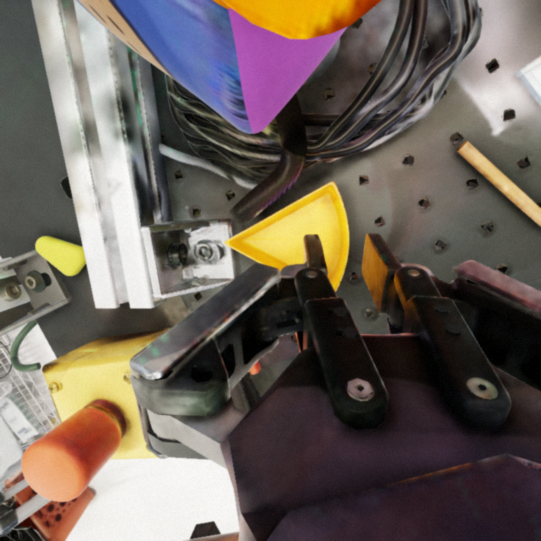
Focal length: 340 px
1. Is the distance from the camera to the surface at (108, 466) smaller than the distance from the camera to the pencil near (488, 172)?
no
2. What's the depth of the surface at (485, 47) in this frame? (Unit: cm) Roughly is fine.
17
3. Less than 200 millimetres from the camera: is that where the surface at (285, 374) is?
yes
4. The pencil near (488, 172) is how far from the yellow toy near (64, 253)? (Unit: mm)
274
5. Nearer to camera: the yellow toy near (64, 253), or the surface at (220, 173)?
surface at (220, 173)
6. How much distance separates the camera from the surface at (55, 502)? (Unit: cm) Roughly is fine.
120
